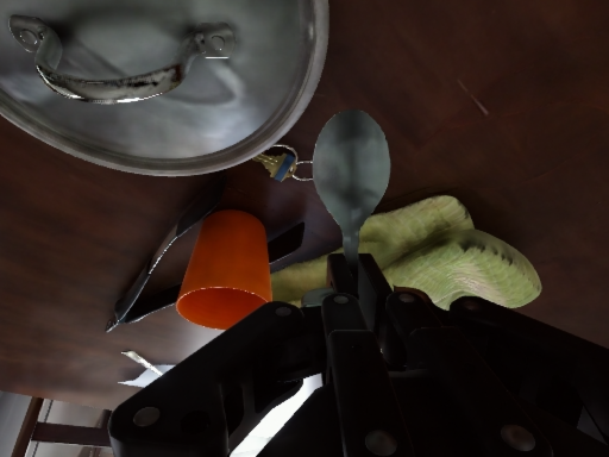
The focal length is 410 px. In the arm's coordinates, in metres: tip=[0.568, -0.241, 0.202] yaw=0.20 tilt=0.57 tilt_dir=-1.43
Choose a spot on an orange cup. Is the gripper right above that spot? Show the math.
Orange cup: pixel (237, 268)
Where the gripper would land: (330, 78)
Error right in the picture ~ -0.062 m
Error up in the picture ~ -0.120 m
Picture right, in the arm's axes = (cos(yaw), sin(yaw)) = (cos(0.20), sin(0.20)) = (0.980, 0.199)
Picture up, in the arm's axes = (-sin(yaw), cos(yaw)) = (-0.199, 0.980)
Move = error right * picture right + error up * picture up = -0.062 * (0.980, 0.199) + (-0.120) * (-0.199, 0.980) = (-0.037, -0.130) m
Goal = tip + move = (0.568, -0.241) + (-0.037, -0.130) = (0.531, -0.371) m
Distance to move = sqrt((-0.037)**2 + (-0.130)**2) = 0.135 m
Lined up (within 0.02 m)? 0.135 >= 0.02, so no
